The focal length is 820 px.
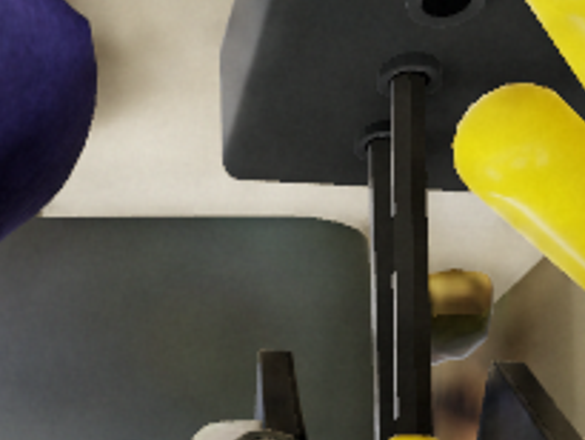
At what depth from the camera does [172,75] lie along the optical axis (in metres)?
0.277

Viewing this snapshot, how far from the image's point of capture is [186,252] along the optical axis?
14.68 inches

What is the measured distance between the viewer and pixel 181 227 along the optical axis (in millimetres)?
377

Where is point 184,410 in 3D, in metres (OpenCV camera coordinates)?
(-0.048, 0.083, 0.349)

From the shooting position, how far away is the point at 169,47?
262 mm

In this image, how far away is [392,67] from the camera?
0.199 meters

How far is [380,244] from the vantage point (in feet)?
0.690

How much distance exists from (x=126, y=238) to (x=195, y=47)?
136 mm

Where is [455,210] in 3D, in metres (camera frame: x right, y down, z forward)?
(0.072, -0.003, 0.381)

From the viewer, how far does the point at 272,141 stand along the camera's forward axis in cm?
22.3

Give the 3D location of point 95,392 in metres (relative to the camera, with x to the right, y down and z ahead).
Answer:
(-0.087, 0.076, 0.349)

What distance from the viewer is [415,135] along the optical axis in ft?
0.644

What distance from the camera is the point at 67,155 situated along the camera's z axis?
24.7 cm

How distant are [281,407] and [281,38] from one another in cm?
8.9
